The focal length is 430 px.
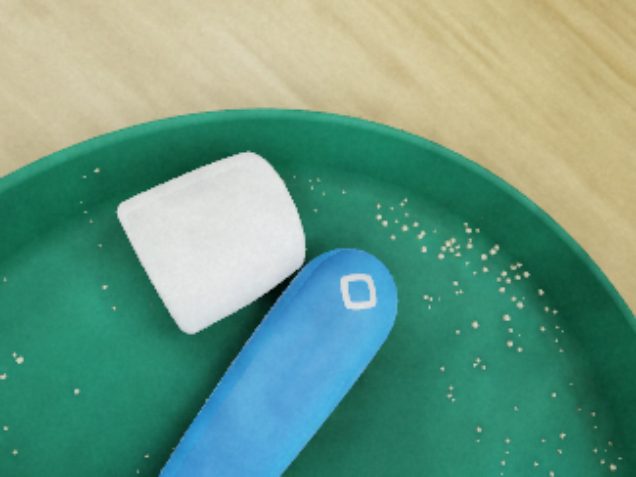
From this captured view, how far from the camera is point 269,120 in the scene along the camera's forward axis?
9.6cm

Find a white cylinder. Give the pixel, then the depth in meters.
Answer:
(190, 247), 0.076 meters

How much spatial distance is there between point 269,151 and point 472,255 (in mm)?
62

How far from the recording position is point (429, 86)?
135mm

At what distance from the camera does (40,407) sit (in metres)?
0.088

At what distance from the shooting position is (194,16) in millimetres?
122

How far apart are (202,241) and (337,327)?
3.1cm

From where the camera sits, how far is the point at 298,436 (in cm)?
8.1

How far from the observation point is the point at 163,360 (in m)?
0.095

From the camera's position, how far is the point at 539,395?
11.3cm

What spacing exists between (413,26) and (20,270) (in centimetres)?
12.8

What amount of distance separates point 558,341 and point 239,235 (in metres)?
0.095

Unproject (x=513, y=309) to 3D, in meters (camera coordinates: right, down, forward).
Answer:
(0.055, 0.020, 0.118)

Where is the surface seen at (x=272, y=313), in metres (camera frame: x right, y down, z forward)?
(-0.009, 0.015, 0.089)

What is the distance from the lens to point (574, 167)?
0.142 meters
